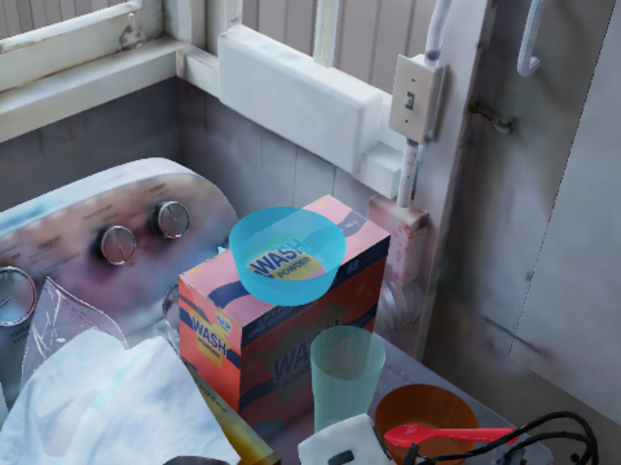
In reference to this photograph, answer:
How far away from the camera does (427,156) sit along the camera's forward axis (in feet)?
3.653

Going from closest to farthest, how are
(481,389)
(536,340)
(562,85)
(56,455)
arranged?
(56,455) < (562,85) < (536,340) < (481,389)

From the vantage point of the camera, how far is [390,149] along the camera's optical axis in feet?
3.844

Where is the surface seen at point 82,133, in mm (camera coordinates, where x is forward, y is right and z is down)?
(1331, -355, -154)

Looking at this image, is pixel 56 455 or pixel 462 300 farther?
pixel 462 300

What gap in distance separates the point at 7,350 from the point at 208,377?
0.254 meters

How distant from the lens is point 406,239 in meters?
1.149

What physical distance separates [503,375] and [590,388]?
0.460ft

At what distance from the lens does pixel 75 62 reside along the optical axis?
1289 mm

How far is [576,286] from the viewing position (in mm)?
1067

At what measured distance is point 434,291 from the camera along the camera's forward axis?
1.243m

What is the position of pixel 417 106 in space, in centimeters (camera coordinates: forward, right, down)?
(104.8, 13.3, -15.7)

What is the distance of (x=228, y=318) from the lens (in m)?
0.832

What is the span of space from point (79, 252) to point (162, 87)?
1.477 feet

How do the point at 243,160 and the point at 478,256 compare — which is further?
the point at 243,160

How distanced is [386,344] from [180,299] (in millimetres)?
335

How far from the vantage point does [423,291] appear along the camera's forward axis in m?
1.228
